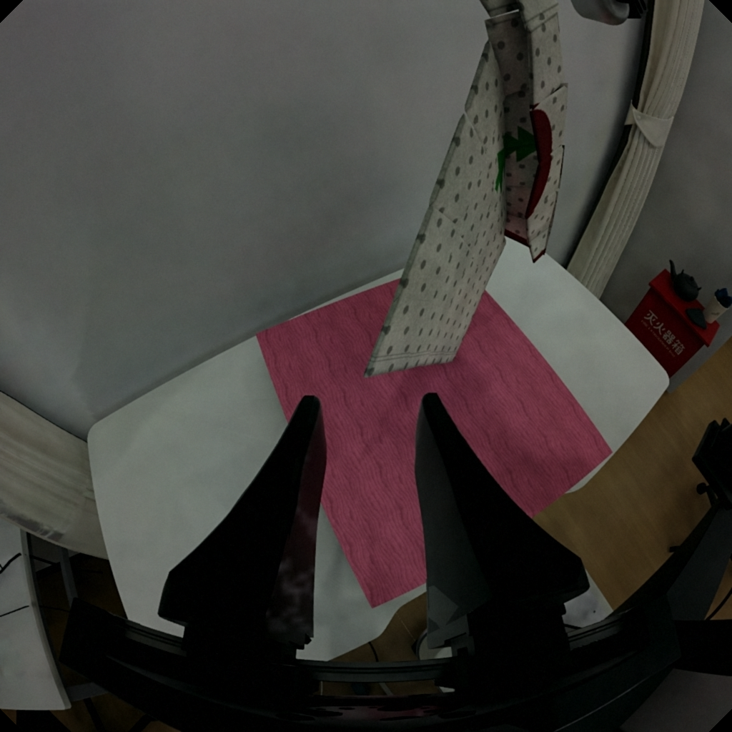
What's nearer the camera in this picture, the spot at (126, 509) or the teapot at (688, 291)? Use a full sentence.
Answer: Weighing the spot at (126, 509) against the teapot at (688, 291) for camera distance, the nearer is the spot at (126, 509).
Estimate the real-world distance between the spot at (319, 74) and the teapot at (688, 291). Use a full sentence.
Answer: The vector from the spot at (319, 74) to the teapot at (688, 291) has a length of 1396 mm.
Quick one: the spot at (308, 155) nearer the lens than the spot at (606, 112)?
Answer: Yes
Determine the distance from the spot at (308, 155) to the spot at (264, 129). Use a full sentence.
Answer: Between the spot at (308, 155) and the spot at (264, 129), the distance is 89 mm.
Does the spot at (264, 129) fall at a range of less than 600 mm from the camera?
Answer: Yes
What is the depth value of the spot at (238, 482)? Use a full sentence.
Answer: By my estimate, the spot at (238, 482) is 527 mm from the camera.
Is the spot at (165, 454) nearer to the camera than the spot at (319, 74), or the other way round? Use a full sentence.
Answer: Of the spot at (319, 74) and the spot at (165, 454), the camera is closer to the spot at (319, 74).
Estimate how far the spot at (126, 509) lies from the spot at (238, 482) in the physical scene. Use a full sentence.
Answer: The distance from the spot at (238, 482) to the spot at (126, 509) is 243 mm.
